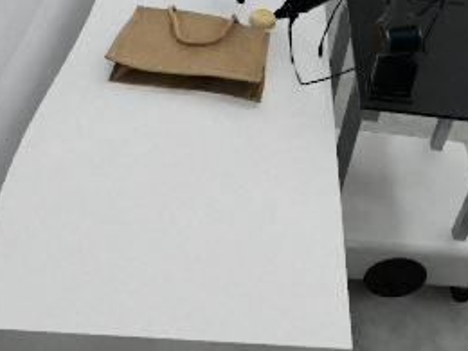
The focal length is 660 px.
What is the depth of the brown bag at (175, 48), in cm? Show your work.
Real size ≈ 36.5 cm
Endpoints: (113, 40), (265, 60)
Size in pixels = √((265 − 113)² + (60 − 40)²) = 153 px
Depth = focal length × real size / size in pixels = 660 × 36.5 / 153 = 157.5 cm
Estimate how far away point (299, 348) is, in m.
1.112
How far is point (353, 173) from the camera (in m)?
2.174
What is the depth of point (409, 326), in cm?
204.6
